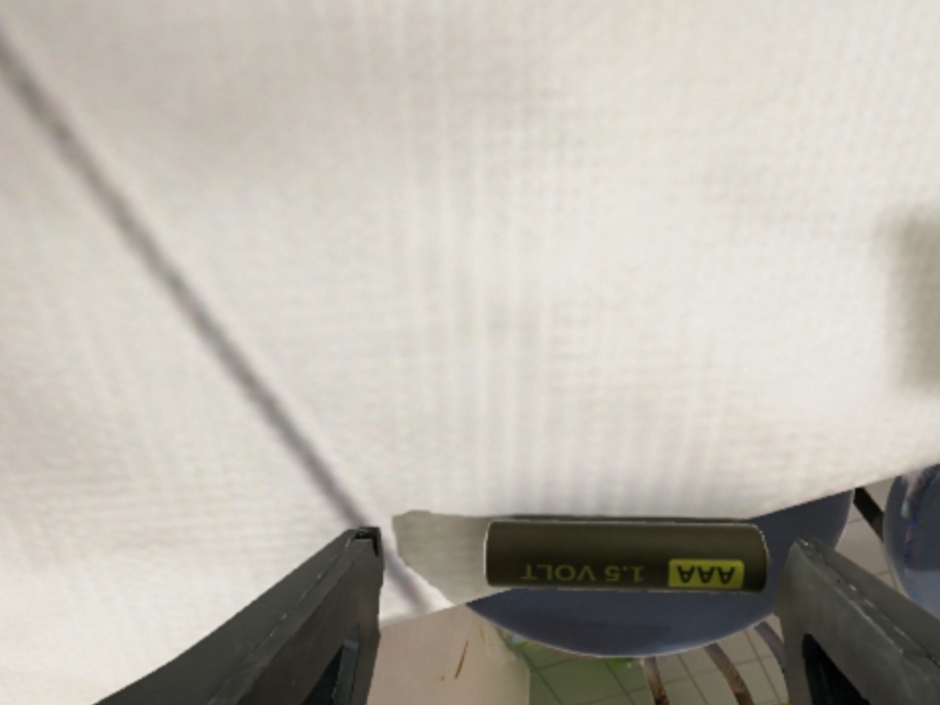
Vertically, in the gripper's view, how far is the spot at pixel [867, 212] from the jaws' center line? Nudge it 5.4 cm up.
You're trying to reach the spot at pixel [470, 516]. Move left or right? From what I can see, left.
Work out how much the end effector should move sideways and vertically to point at the spot at pixel [520, 354]. I'd say 0.9 cm left and 3.3 cm up.
State the lateral offset of the spot at pixel [867, 212] with respect to the gripper tips. Approximately 3.5 cm right.
Forward distance along the tool axis, fingertips to the spot at pixel [867, 212]? Roughly 0.7 cm ahead of the tips.
How far forward is the spot at pixel [470, 516], measured from the fingertips along where the gripper points? Something like 0.8 cm.
